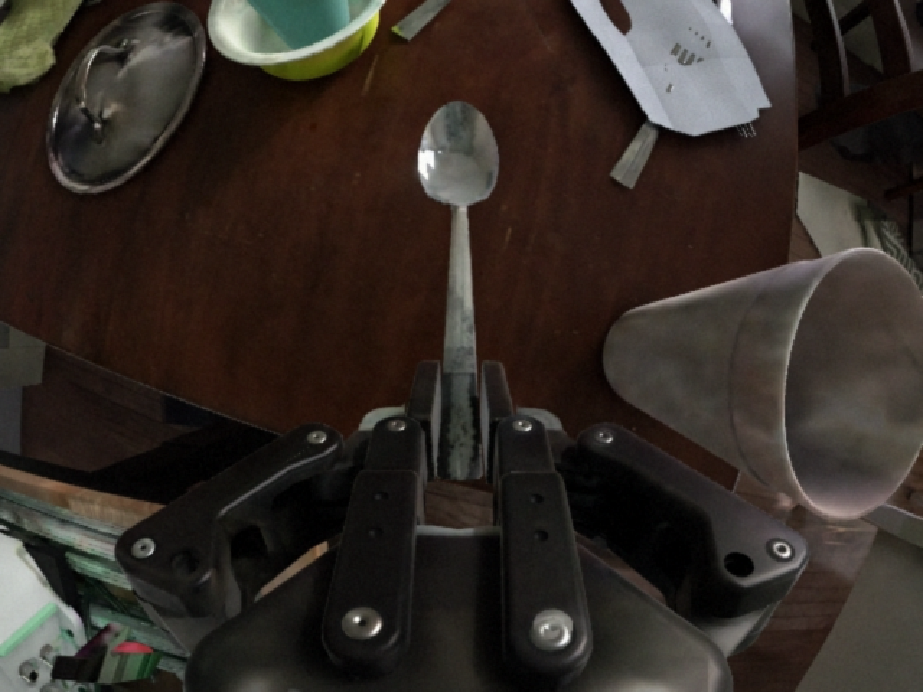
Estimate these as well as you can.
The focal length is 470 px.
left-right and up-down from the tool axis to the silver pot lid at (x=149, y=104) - 257 mm to the left, then 143 mm up
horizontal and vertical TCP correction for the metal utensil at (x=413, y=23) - 36 mm to the left, then 182 mm up
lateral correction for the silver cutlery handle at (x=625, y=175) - right
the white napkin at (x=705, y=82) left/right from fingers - 195 mm to the right
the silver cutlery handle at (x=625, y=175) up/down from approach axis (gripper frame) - 66 mm up
